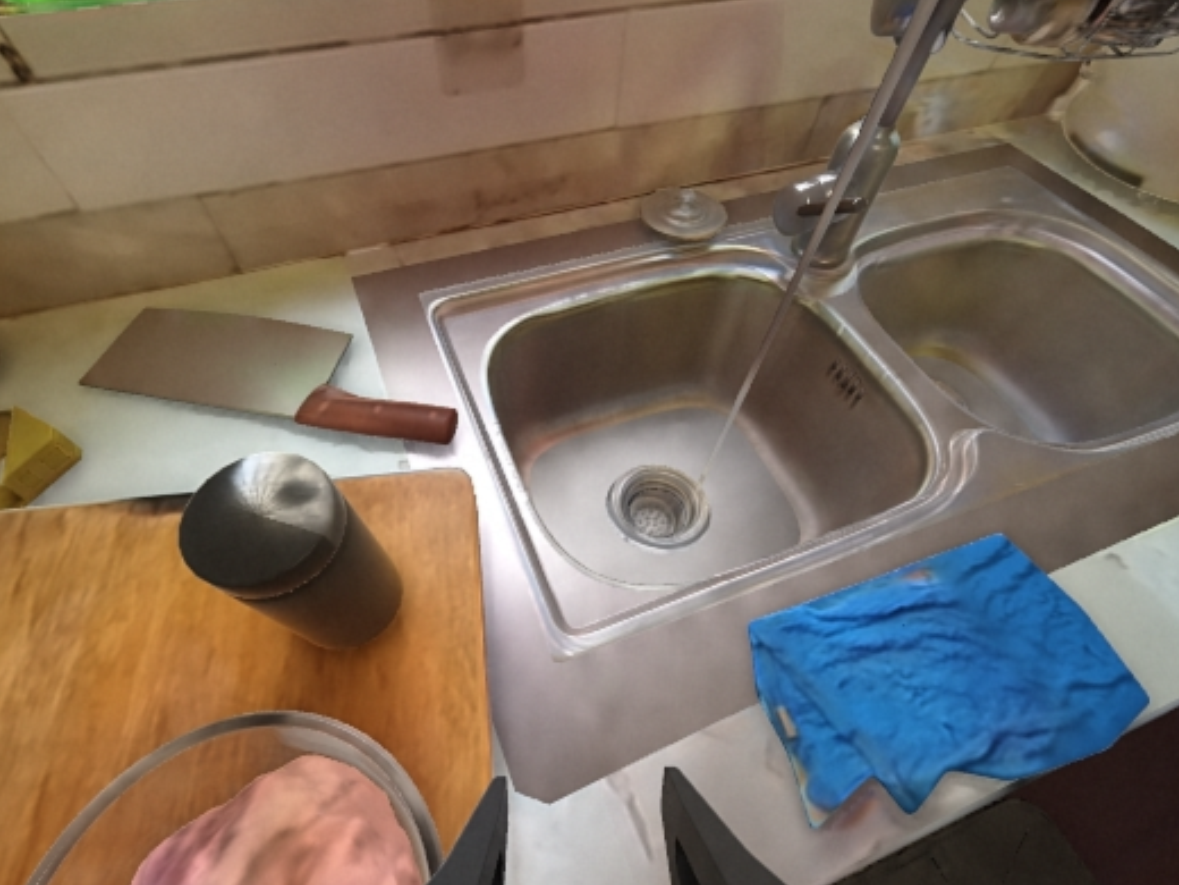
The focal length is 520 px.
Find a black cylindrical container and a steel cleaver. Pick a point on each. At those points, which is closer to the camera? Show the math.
Black cylindrical container: pixel (230, 527), depth ≈ 19.8 cm
Steel cleaver: pixel (155, 355), depth ≈ 41.5 cm
Depths: 19.8 < 41.5
Closer: black cylindrical container
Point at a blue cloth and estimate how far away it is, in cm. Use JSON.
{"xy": [1019, 647], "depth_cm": 30.9}
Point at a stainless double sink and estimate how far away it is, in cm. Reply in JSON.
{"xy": [1010, 273], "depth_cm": 58.6}
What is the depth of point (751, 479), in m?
0.59
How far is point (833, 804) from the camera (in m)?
0.27
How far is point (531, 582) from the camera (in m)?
0.33
